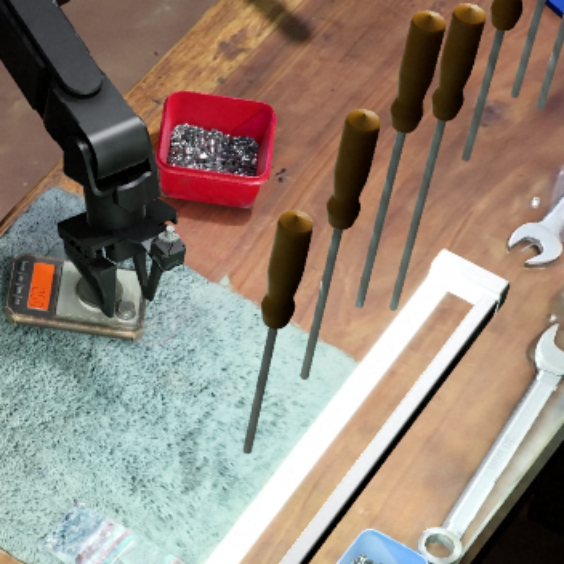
Input: How far is the red tray near [226, 111] to the steel wrench near [518, 425]? Use cm.
Output: 47 cm.
Input: Is the red tray near [226, 111]'s width bigger than 20 cm? Answer yes or no.
Output: No.
